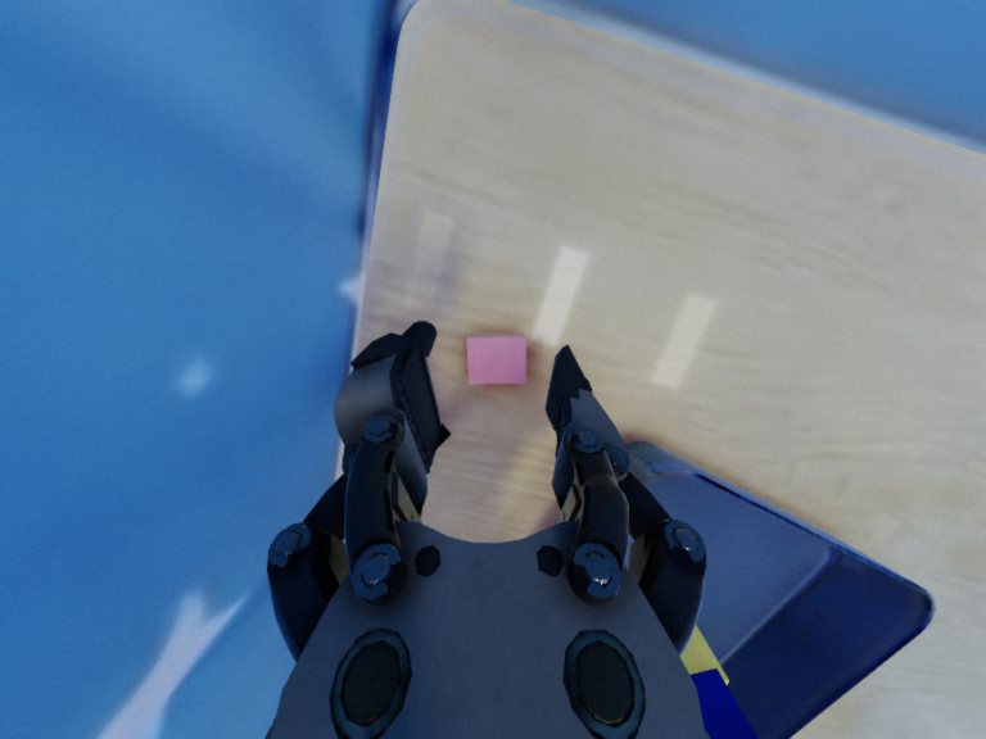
Am I, at my fingertips, closer than 3 centimeters to the pink block? (Y/N)
Y
Quick one: fingertip distance to pixel [524, 345]?
1.9 centimeters
